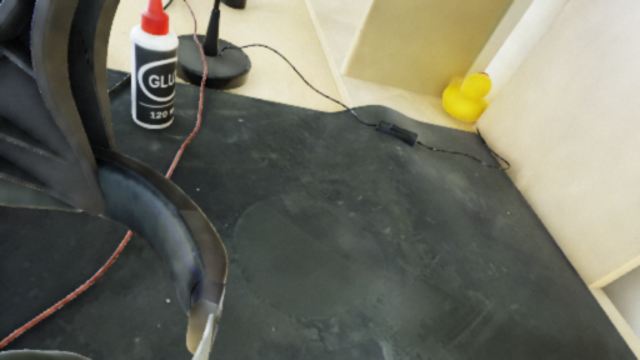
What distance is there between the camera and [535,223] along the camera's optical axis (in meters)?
0.484

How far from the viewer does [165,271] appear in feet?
0.970

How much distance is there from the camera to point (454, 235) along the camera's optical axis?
0.409 m

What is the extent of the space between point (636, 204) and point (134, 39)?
534 mm

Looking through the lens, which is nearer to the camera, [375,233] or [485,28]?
[375,233]

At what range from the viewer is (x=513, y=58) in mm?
630

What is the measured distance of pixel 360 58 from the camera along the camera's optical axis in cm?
59.5

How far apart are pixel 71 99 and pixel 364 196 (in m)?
0.311

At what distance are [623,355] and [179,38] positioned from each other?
25.50 inches

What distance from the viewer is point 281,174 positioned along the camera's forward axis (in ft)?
1.373

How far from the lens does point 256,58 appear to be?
0.598 meters

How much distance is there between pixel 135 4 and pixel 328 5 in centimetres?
41.8

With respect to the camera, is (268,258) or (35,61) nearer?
(35,61)

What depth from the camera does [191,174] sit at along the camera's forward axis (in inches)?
14.80

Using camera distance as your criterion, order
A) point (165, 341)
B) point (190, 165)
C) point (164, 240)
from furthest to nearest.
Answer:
point (190, 165), point (165, 341), point (164, 240)

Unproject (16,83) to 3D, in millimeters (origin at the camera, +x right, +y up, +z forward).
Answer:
(-133, 43, 162)

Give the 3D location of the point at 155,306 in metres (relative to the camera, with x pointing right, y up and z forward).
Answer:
(-0.123, -0.095, 0.274)

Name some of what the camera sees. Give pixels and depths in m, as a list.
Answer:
- headphones (195, 246): 0.160 m
- glue bottle (156, 105): 0.382 m
- black desktop microphone (231, 68): 0.511 m
- yellow rubber duck (471, 101): 0.614 m
- inline cord switch (384, 126): 0.502 m
